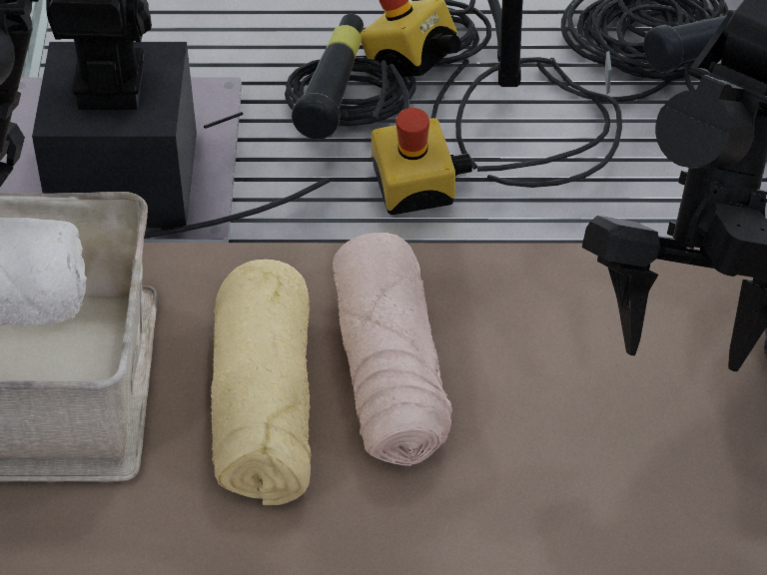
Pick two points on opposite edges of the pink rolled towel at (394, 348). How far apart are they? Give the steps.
Actual size: about 7.4 cm
Endpoints: (347, 357), (433, 341)
Size in the image = sqrt((433 - 347)^2 + (357 - 341)^2) = 87 px
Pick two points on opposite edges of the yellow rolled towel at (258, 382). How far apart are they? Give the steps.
Actual size: about 8.0 cm
Endpoints: (211, 383), (307, 381)
Size in the image = sqrt((307 - 211)^2 + (383 - 381)^2) = 96 px
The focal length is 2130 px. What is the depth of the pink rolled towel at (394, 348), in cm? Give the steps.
Depth = focal length * actual size / size in the image = 2130 * 7.4 / 87 = 181.2 cm
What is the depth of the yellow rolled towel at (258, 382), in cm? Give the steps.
Depth = focal length * actual size / size in the image = 2130 * 8.0 / 96 = 177.5 cm
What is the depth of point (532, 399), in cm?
183.7
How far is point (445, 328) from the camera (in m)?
1.894
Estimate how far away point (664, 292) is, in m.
1.920
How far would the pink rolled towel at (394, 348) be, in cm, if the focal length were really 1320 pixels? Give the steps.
Depth = focal length * actual size / size in the image = 1320 * 7.4 / 87 = 112.3 cm
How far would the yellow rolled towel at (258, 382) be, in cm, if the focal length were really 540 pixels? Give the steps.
Depth = focal length * actual size / size in the image = 540 * 8.0 / 96 = 45.0 cm
